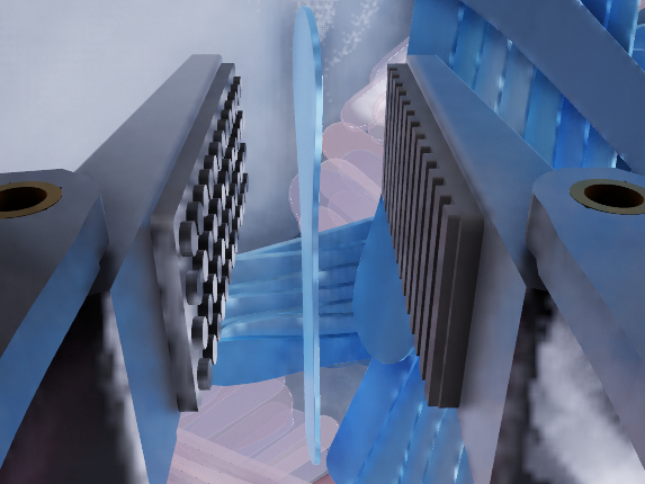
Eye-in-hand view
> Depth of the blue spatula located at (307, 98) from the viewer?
Roughly 14.3cm.
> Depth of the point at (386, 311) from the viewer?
Roughly 16.0cm.
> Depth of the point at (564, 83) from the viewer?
Roughly 11.9cm.
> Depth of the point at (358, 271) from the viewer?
Roughly 16.5cm.
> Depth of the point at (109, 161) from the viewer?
Roughly 6.5cm.
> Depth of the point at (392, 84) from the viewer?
Roughly 9.8cm.
